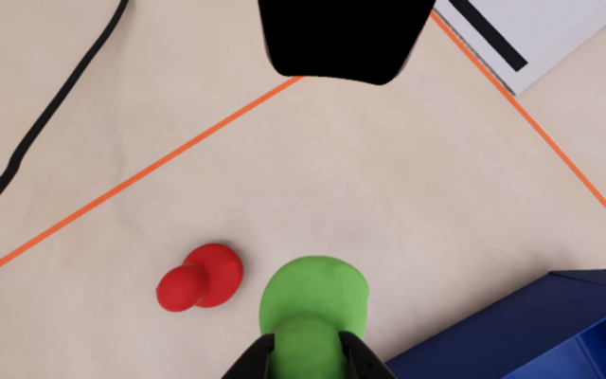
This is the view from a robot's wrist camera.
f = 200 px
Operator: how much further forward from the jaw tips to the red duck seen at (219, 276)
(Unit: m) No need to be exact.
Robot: 0.07m.
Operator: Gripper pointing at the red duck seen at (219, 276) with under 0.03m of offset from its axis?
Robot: No.
